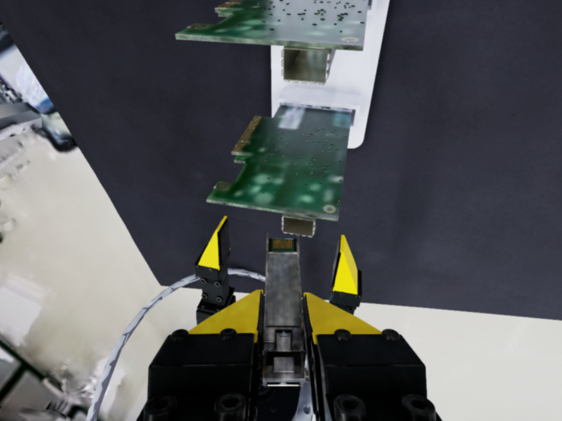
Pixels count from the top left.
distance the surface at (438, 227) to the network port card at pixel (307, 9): 254 millimeters
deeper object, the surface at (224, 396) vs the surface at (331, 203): the surface at (331, 203)
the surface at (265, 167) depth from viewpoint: 180 millimeters
